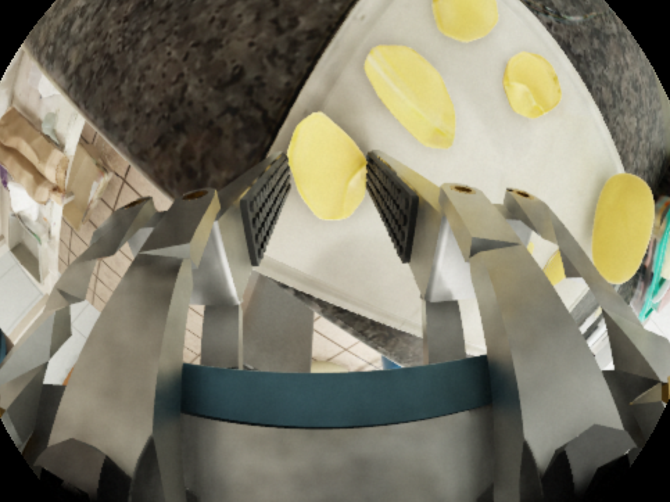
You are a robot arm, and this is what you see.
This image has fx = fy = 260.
What distance separates the peeled yellow potato at pixel (617, 230) from the camera?
A: 5.5 centimeters B: 48.5 centimeters C: 11.4 centimeters D: 23.5 centimeters
=> C
The potato slice at pixel (337, 182) and the brown paper bag at pixel (54, 172): which is further from the camera?
A: the brown paper bag B: the potato slice
=> A
How far apart, point to point, are pixel (483, 168) and the potato slice at pixel (337, 182)?
A: 9.5 centimeters B: 6.4 centimeters
=> A
If you measured straight from the peeled yellow potato at pixel (617, 230) to the brown paper bag at pixel (54, 172) with a ruler, what would you get?
A: 104.2 centimeters B: 1023.7 centimeters C: 223.2 centimeters D: 478.0 centimeters
=> A
Would you say pixel (61, 183) or pixel (563, 169) is farther from the camera?
A: pixel (61, 183) B: pixel (563, 169)
=> A
In this picture, how far from the camera is pixel (366, 297)?
A: 9.2 centimeters B: 18.6 centimeters C: 4.6 centimeters
=> B
